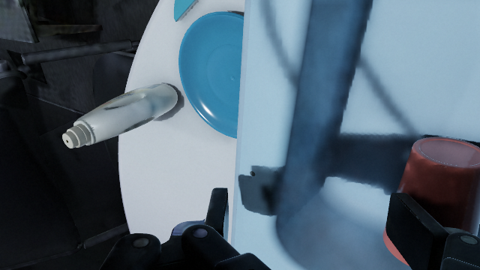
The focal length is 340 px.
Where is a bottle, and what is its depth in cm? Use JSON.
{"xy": [123, 118], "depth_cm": 26.8}
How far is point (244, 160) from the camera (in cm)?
16.1
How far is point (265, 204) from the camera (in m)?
0.167
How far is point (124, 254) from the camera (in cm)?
10.2
